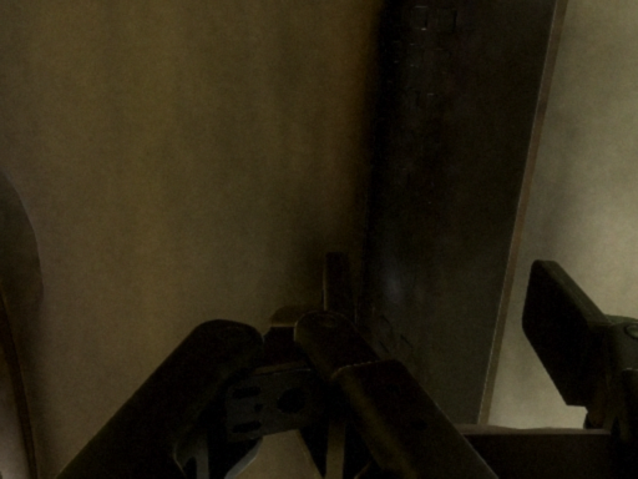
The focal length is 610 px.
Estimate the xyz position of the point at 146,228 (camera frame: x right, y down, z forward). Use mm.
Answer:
(-43, -3, 150)

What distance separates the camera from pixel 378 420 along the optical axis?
87 mm

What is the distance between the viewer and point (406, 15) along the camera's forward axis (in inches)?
6.55

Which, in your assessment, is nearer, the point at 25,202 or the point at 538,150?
the point at 25,202

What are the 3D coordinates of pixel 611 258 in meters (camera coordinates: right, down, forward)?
(0.100, 0.007, 0.206)

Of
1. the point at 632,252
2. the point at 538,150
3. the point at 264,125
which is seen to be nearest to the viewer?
the point at 264,125

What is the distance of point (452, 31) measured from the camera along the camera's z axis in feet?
0.481

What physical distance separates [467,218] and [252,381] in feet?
0.255

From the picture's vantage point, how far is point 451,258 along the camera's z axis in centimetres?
16.4

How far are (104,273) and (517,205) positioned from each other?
0.371 feet

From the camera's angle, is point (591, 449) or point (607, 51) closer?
point (591, 449)

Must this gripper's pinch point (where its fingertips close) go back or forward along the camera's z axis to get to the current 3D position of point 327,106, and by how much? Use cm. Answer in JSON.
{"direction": "back", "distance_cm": 2.0}

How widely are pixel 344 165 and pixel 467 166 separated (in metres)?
0.033

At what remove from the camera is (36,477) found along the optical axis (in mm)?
219

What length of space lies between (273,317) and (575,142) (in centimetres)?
14.0

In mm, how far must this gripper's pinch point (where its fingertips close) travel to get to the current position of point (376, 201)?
36

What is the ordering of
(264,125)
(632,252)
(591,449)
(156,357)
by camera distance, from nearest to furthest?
1. (591,449)
2. (264,125)
3. (156,357)
4. (632,252)

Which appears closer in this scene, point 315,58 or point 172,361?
point 172,361

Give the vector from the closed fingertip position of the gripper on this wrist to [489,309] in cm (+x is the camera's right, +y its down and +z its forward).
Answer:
(1.7, 0.8, 0.6)

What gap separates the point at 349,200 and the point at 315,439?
74 mm

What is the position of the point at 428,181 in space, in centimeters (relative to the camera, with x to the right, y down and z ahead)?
(2.9, -1.6, 16.3)

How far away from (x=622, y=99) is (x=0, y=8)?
185 millimetres

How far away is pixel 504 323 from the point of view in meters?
0.253

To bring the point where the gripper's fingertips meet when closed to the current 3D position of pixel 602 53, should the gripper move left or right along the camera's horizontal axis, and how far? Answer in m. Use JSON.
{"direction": "right", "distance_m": 0.062}

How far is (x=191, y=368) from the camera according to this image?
4.09 inches

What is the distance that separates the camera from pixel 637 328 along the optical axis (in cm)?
12.2

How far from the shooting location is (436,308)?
0.169 m
